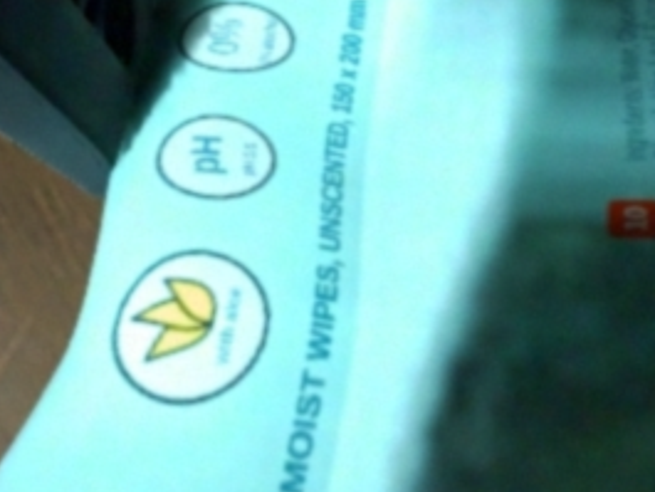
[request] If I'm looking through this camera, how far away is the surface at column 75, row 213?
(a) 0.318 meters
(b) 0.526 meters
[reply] a
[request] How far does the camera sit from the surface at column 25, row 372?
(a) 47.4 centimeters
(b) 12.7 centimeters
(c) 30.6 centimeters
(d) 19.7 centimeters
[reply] c
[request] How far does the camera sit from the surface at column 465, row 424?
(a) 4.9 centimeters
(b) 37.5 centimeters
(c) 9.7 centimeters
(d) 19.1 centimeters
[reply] c
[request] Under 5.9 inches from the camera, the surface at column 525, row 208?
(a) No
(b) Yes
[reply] b
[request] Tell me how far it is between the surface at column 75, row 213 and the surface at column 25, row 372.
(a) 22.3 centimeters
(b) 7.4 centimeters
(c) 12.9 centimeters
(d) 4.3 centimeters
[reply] d
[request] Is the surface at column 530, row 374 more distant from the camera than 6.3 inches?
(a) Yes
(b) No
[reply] b
